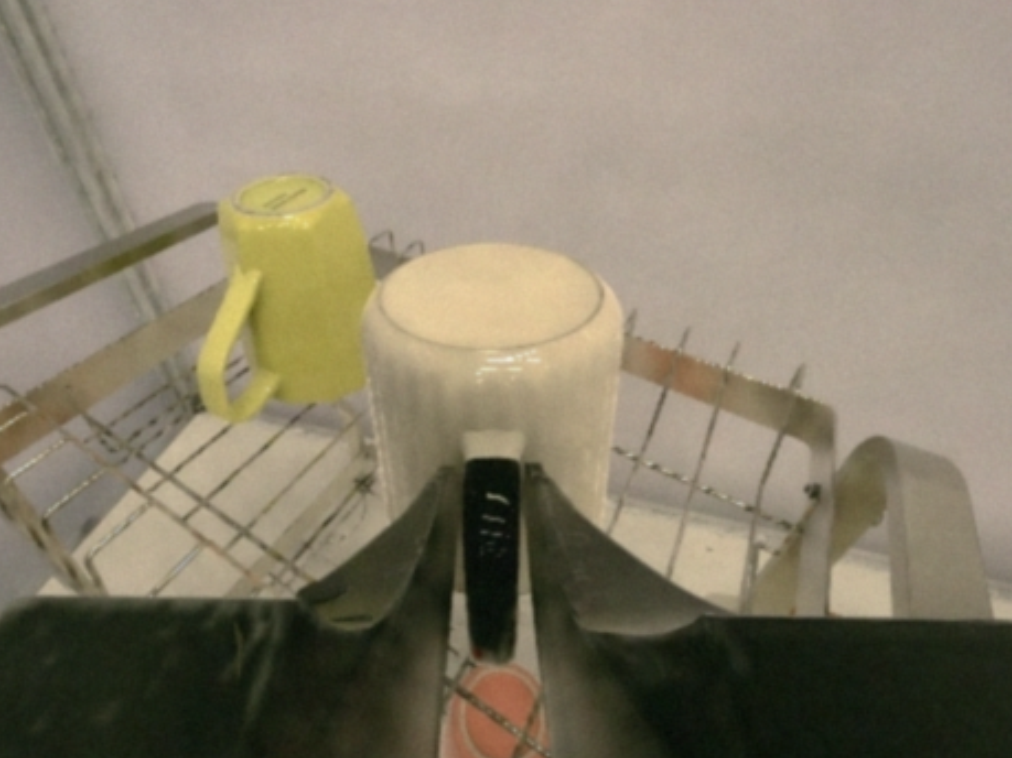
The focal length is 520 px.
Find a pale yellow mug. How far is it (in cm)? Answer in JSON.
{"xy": [311, 318], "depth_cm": 26.9}
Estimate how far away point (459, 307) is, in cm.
16.1
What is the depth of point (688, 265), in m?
0.48
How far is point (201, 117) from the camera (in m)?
0.52
